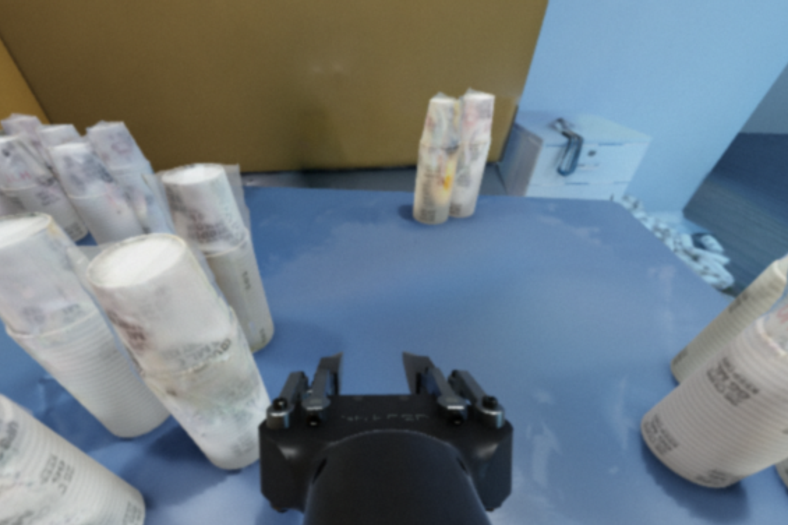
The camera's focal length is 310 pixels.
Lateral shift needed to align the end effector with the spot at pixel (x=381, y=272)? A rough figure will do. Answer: right: 0.02 m
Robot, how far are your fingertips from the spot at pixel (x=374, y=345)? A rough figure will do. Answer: around 0.09 m
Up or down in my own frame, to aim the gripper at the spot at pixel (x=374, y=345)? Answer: down
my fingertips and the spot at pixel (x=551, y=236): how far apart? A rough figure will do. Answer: around 0.39 m
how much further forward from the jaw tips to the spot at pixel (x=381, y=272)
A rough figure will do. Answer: around 0.18 m
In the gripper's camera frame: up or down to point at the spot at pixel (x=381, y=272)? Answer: up
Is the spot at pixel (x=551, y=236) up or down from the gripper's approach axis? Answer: up
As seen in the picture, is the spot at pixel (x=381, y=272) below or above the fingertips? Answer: above
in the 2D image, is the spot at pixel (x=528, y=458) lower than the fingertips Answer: yes
